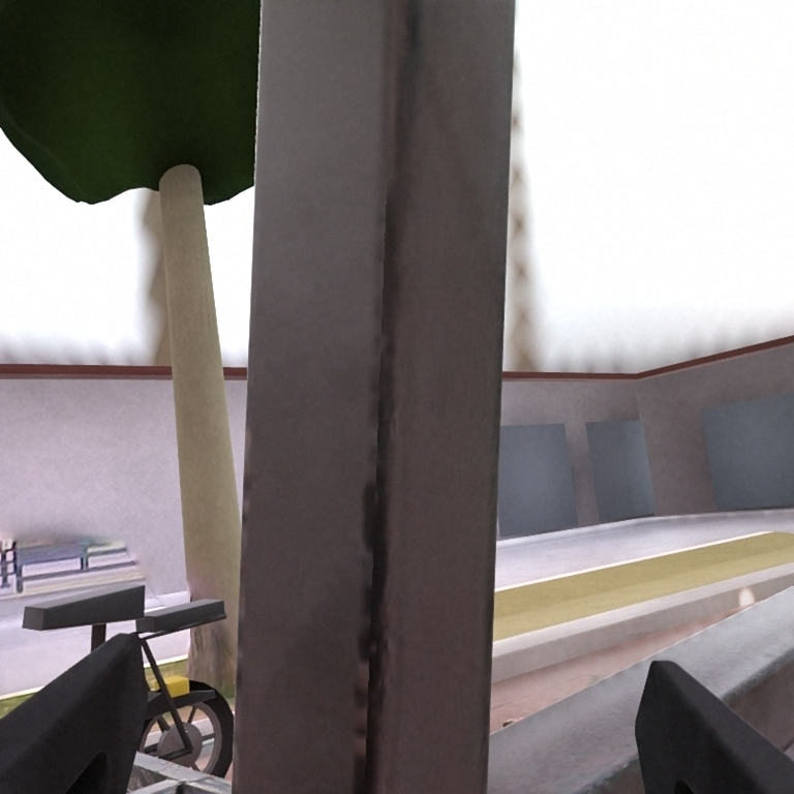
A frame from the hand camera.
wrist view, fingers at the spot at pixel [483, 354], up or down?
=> Up
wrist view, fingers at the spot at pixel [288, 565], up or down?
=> Up
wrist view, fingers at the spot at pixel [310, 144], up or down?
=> Up
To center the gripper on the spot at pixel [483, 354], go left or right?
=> Right
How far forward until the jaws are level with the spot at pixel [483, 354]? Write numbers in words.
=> Twenty-eight millimetres
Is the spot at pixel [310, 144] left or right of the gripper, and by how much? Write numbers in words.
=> Left thirteen millimetres
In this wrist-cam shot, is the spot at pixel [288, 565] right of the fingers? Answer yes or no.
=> No
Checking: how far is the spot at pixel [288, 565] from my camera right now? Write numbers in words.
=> One hundred eight millimetres
